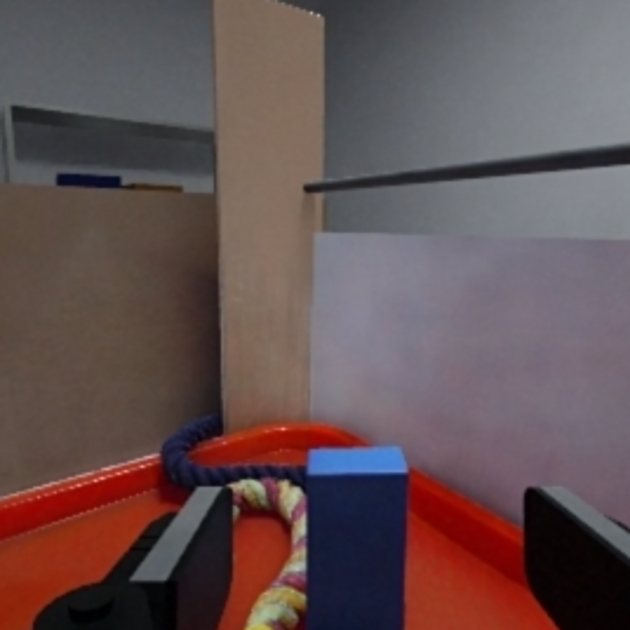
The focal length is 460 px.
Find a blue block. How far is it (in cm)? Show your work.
Position in the image: (353, 485)
Endpoints: (306, 551), (406, 551)
Apparent span = 406 - 306 = 100 px
Actual span ≈ 2.9 cm
Distance = focal length × actual span / apparent span = 460 × 2.9 / 100 = 13.3 cm
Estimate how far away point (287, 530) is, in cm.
26.3
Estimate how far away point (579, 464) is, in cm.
22.0
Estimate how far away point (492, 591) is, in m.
0.22
